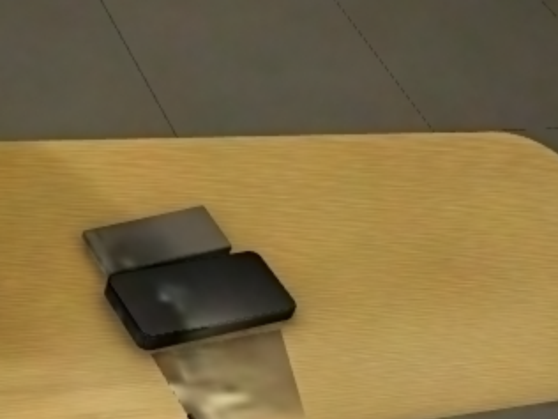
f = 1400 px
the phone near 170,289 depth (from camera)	35 inches
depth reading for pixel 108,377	33 inches
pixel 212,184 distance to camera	40 inches
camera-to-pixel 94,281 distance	35 inches
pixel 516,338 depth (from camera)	38 inches
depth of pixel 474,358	37 inches
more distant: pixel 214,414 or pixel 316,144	pixel 316,144
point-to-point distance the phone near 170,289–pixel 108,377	3 inches
